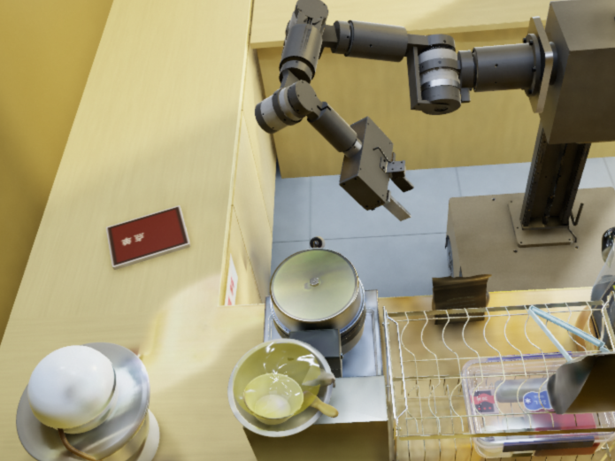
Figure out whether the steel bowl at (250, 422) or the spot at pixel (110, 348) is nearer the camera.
That's the steel bowl at (250, 422).
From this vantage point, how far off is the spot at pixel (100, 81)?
It's about 7.5 feet away.
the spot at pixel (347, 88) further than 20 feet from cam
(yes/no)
no
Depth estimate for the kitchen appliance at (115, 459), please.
Around 4.4 feet.
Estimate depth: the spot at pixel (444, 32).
Roughly 7.6 feet from the viewpoint.
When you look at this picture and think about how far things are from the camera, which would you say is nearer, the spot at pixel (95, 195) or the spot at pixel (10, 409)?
The spot at pixel (10, 409) is the nearer one.
